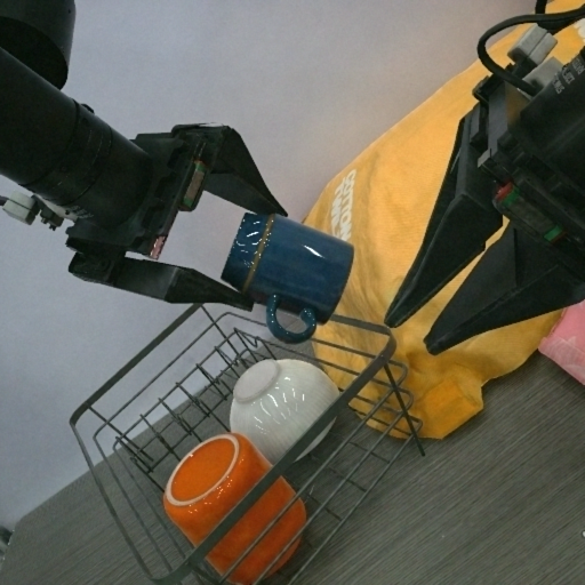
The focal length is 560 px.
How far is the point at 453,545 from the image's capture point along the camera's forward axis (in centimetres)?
39.7

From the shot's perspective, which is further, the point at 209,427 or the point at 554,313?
the point at 209,427

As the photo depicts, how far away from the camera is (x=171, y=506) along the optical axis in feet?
1.385

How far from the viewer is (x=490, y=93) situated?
27.6cm

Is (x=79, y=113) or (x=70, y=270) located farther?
(x=70, y=270)

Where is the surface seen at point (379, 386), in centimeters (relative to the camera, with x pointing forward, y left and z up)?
(54.1, -8.5, -9.2)

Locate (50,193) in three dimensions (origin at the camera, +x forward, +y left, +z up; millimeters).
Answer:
(311, 135, 55)

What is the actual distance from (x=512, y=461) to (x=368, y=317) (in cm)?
18.8

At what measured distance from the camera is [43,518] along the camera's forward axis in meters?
0.785

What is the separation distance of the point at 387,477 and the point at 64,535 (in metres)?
0.468

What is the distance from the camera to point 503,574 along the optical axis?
1.183ft

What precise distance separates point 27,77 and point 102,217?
8.5 centimetres

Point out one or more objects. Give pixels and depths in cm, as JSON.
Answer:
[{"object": "black wire dish rack", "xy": [291, 456], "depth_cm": 39.0}, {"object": "dark blue mug", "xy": [318, 277], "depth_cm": 37.0}]

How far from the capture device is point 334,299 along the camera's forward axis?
0.374m

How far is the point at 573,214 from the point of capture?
0.223m

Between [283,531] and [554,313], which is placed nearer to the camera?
[283,531]

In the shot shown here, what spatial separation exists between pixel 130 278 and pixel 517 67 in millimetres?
264

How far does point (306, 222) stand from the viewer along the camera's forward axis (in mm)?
789
